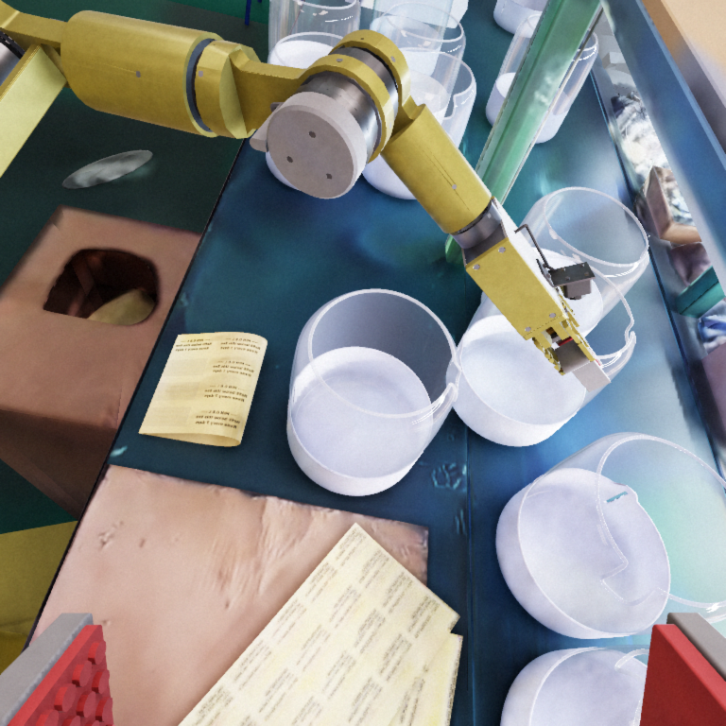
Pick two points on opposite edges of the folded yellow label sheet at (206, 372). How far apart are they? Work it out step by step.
Real size ≈ 14.9 cm
Edge pixels: (188, 441), (218, 332)
Size in pixels = √((218 - 188)² + (441 - 332)²) = 113 px
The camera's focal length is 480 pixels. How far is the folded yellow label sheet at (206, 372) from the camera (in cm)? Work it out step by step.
Distance = focal length × real size / size in pixels = 480 × 14.9 / 113 = 63.3 cm
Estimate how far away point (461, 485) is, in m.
0.615
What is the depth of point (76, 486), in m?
0.921
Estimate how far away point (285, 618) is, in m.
0.493
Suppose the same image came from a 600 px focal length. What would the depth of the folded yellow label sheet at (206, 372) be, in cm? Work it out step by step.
Distance = focal length × real size / size in pixels = 600 × 14.9 / 113 = 79.1 cm
